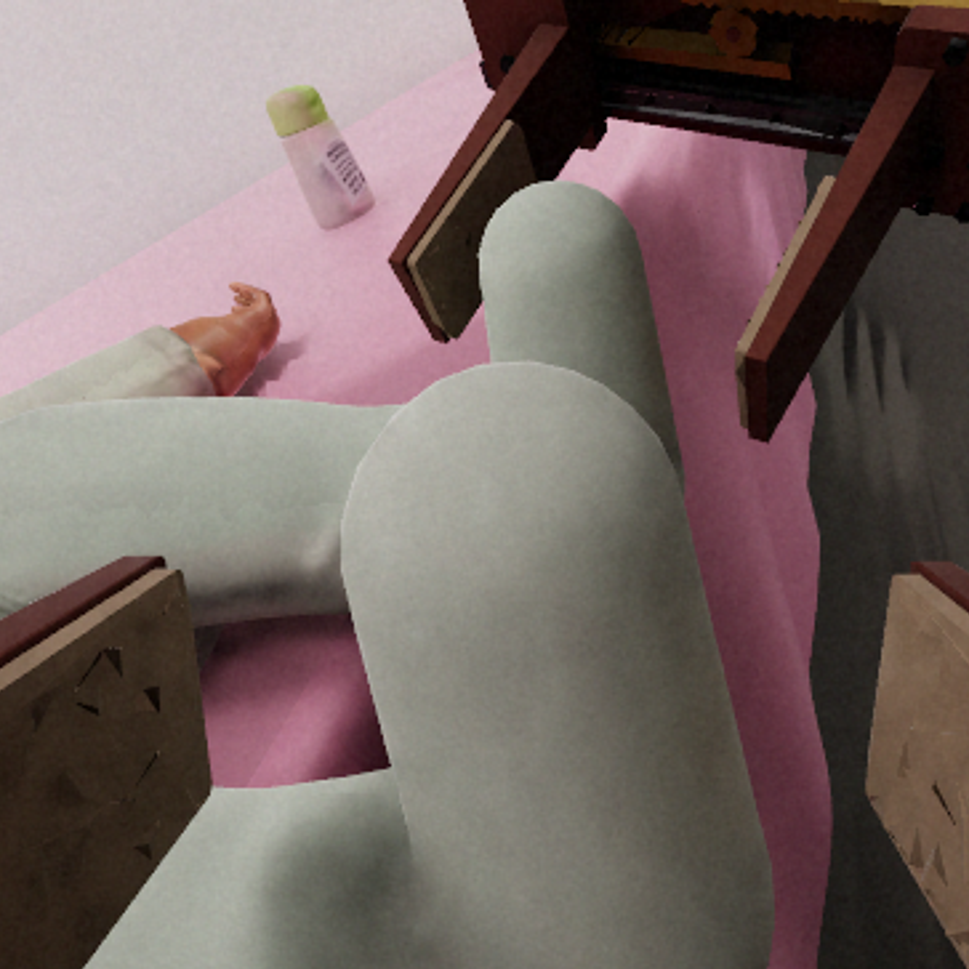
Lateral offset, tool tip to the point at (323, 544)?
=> 4.3 cm left
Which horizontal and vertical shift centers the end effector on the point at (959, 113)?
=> 7.2 cm right, then 6.5 cm up
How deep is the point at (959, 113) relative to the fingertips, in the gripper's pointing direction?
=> 9.2 cm
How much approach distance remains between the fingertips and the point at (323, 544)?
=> 7.5 cm
